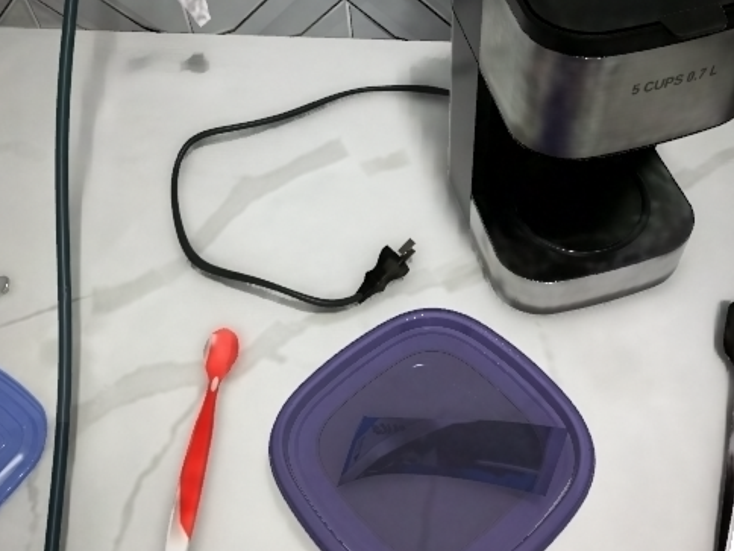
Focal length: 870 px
**Which one's nearer, the spot at column 116, row 232 or the purple lid at column 361, row 469?**
the purple lid at column 361, row 469

**What distance separates the spot at column 352, row 207 from the camera (cm)?**
68.6 centimeters

**How far away from the viewer does the red spoon at column 188, row 500 sit (cm)?**
55.5 centimeters

**Quick one: the spot at column 625, row 492 or the spot at column 388, row 62, which is farther out from the camera?**
the spot at column 388, row 62

**What's the z-distance of the dark teal cable at column 62, row 345 from the camera (cm)?**
55.3 centimeters

**From where this photo was taken, how far away is the spot at column 710, row 524 (cm)?**
53.6 centimeters

**So how far away from us is the spot at column 617, row 448 in this picture (cm)?**
56.6 centimeters

**What is the depth value of the spot at column 84, row 122 (cm)?**
75.5 centimeters

